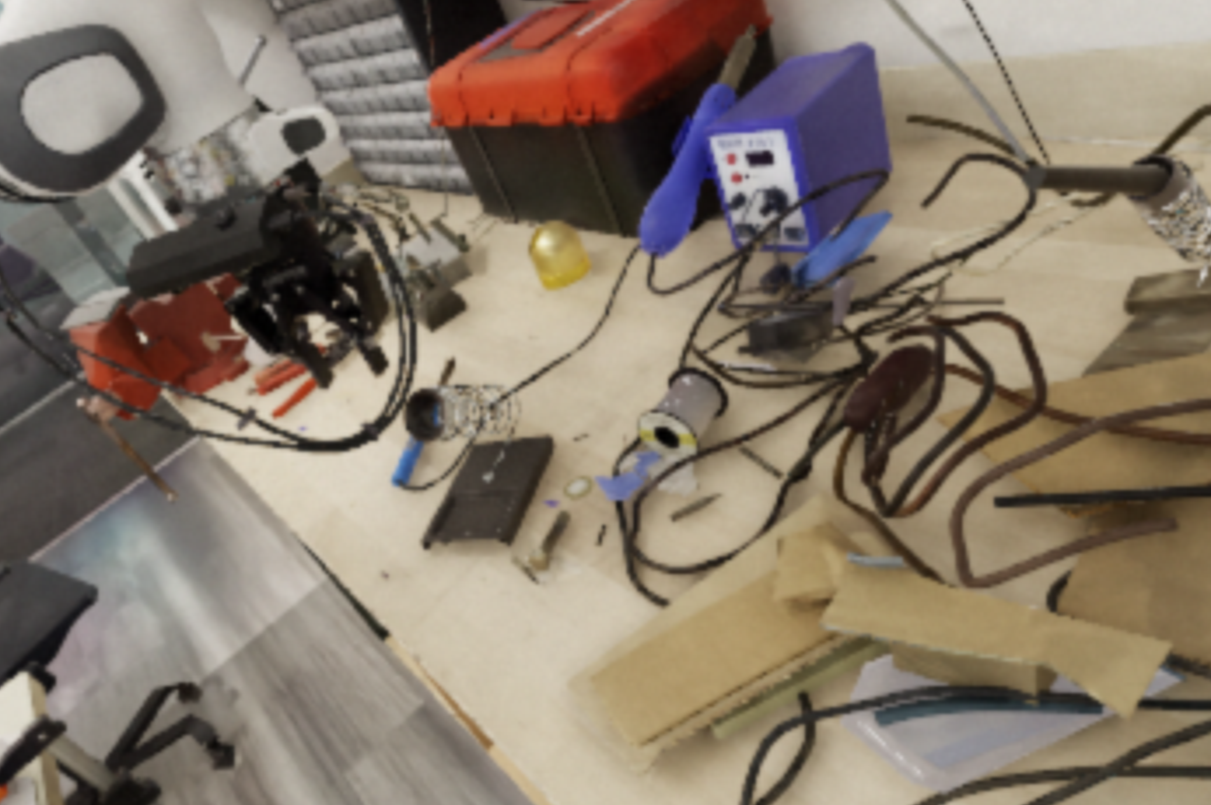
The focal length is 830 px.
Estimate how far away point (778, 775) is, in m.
0.441
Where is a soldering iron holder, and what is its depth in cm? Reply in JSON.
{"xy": [509, 477], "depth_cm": 71.5}
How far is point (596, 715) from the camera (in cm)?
49.2
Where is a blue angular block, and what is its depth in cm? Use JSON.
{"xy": [820, 267], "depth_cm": 73.8}
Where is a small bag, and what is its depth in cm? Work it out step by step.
Position in the image: (915, 733)
Edges: (978, 697), (978, 776)
Size in pixels = 776 - 697 = 79 px
True size: about 3.9 cm
Distance = focal length * true size / size in pixels = 830 * 3.9 / 79 = 41.0 cm
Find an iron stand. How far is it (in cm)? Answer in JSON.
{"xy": [1188, 306], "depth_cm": 56.1}
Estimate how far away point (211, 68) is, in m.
0.560
